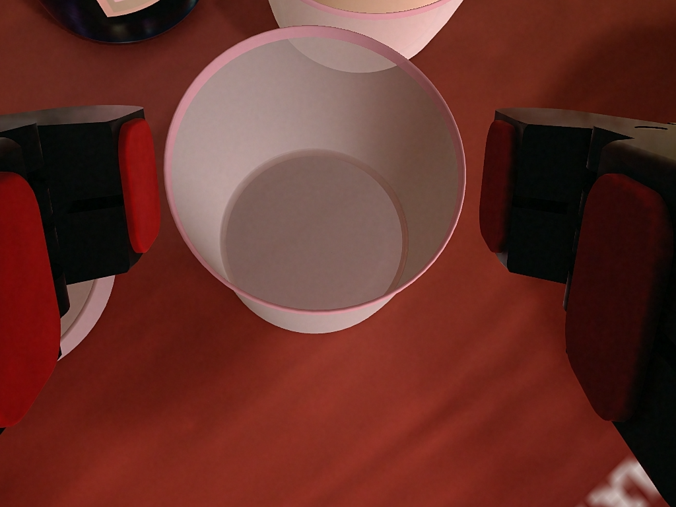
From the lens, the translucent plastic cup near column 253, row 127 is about 22.3cm away.
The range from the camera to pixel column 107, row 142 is 12.5cm.
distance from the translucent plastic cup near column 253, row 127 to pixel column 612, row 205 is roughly 17.0cm
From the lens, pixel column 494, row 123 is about 14.8cm away.
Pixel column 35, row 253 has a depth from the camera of 8.5cm.
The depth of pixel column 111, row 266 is 13.4cm.
